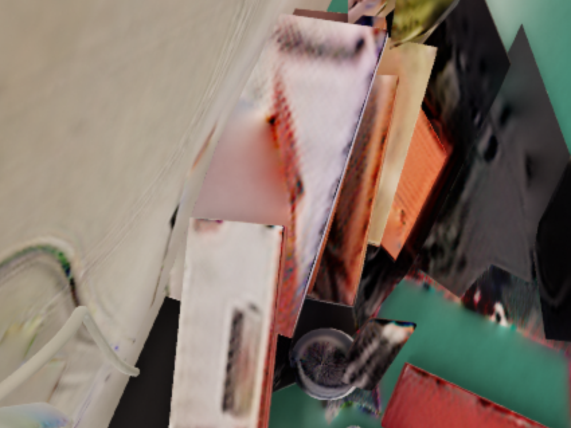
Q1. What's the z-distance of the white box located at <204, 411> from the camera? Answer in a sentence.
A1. The white box located at <204, 411> sits about 41.4 cm away.

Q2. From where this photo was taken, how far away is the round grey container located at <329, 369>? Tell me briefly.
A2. Approximately 44.0 cm.

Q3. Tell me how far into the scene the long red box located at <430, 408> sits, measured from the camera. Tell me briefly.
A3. Looks like 46.0 cm.

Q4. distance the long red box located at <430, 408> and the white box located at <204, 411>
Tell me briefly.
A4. Somewhere around 18.5 cm.

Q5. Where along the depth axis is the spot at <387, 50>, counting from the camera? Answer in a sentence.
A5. I'd estimate 51.6 cm.

